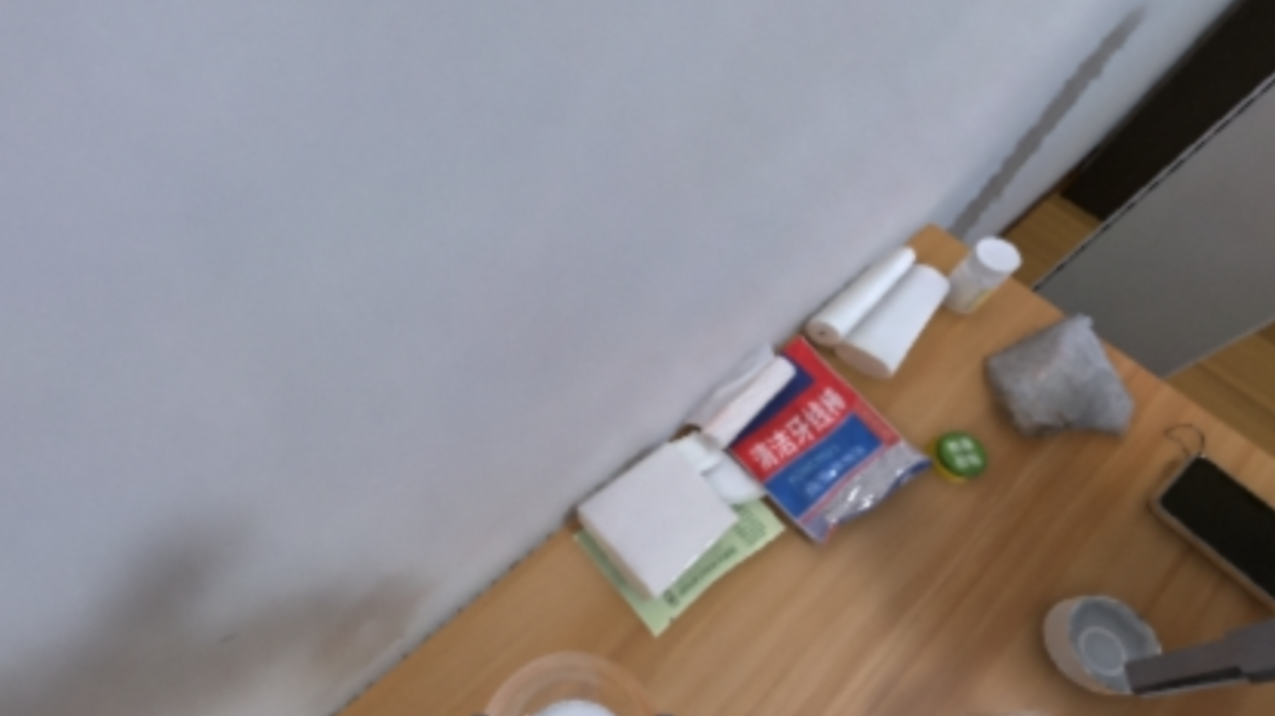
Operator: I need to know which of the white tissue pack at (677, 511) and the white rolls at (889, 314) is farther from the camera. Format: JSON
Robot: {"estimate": "white rolls"}
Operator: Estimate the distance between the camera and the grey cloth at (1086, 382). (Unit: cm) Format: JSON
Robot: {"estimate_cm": 54.2}
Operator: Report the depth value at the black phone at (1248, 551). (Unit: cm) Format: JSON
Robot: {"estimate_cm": 48.5}
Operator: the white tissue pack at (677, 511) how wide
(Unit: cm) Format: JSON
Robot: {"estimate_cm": 9.6}
